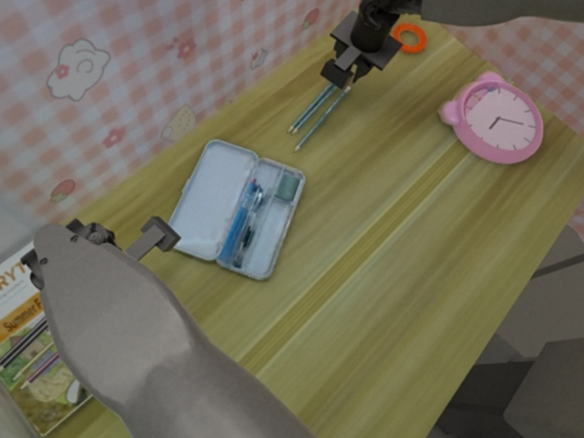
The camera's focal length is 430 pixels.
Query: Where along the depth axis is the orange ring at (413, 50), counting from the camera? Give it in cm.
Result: 88.3
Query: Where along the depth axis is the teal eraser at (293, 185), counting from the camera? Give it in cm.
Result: 73.5
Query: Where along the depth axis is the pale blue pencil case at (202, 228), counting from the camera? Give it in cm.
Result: 69.7
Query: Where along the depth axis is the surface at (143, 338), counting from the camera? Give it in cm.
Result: 31.8
